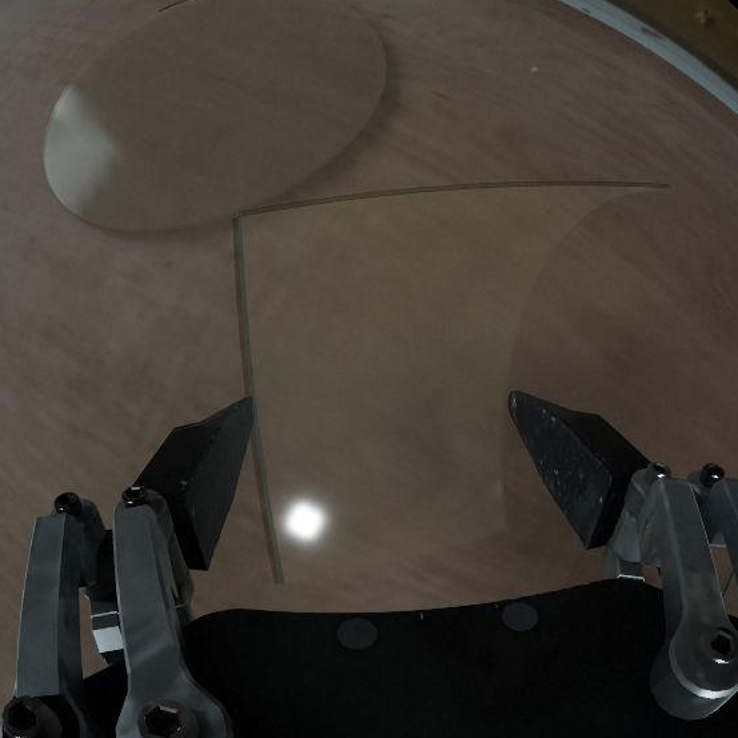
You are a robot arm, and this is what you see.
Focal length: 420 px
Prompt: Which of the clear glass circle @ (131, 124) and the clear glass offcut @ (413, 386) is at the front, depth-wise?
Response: The clear glass offcut is nearer the lens.

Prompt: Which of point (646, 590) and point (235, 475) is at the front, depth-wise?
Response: Point (646, 590) is nearer the lens.

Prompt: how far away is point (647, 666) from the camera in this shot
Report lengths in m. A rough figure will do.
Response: 0.03 m from the camera.

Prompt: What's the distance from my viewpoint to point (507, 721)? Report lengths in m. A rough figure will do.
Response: That's 0.03 m.

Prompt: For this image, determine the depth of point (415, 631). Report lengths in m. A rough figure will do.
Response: I'd say 0.04 m.

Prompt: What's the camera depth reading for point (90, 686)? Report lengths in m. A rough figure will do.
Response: Roughly 0.03 m.

